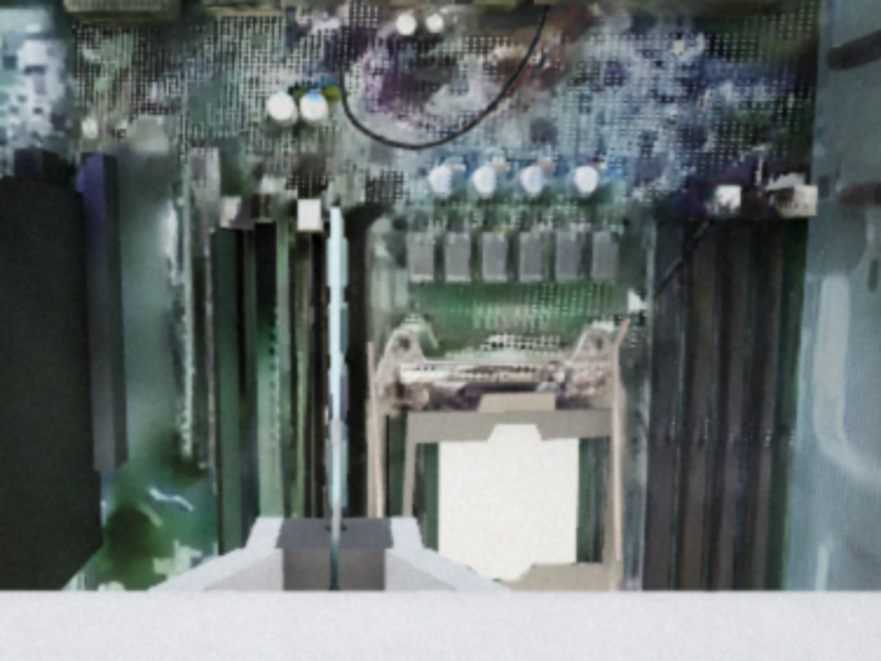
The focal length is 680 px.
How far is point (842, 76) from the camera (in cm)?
19.5
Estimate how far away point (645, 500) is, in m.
0.20
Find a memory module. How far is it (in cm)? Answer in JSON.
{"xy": [333, 256], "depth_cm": 11.9}
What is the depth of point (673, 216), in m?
0.19
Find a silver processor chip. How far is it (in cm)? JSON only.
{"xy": [500, 507], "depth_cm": 19.8}
